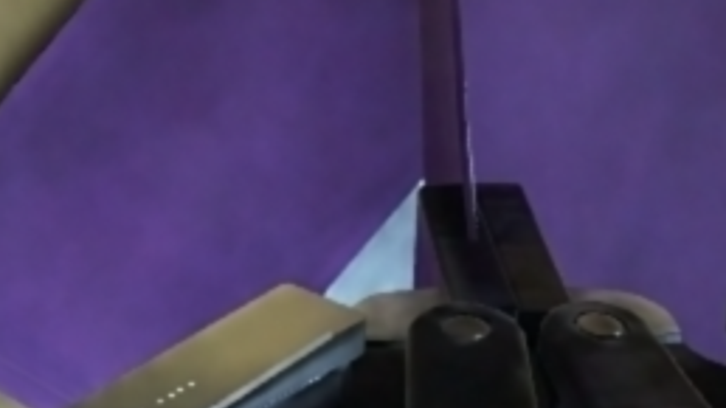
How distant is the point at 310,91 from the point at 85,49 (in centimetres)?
5.7

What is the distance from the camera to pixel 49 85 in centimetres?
27.7

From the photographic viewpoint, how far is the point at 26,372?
0.994 ft

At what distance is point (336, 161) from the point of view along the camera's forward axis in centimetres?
31.1

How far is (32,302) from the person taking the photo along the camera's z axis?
0.294m

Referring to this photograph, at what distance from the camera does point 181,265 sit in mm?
305

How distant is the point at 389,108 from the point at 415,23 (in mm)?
23

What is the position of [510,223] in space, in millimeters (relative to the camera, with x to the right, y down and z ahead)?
(18, 2, 154)

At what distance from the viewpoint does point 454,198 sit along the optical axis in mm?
161

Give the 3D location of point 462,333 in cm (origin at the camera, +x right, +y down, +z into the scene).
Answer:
(1.0, 1.3, 12.3)

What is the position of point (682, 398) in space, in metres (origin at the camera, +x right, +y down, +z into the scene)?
(0.029, 0.018, 0.115)

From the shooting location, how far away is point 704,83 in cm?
27.3

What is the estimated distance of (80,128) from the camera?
281mm

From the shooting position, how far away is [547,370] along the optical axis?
12.5 centimetres
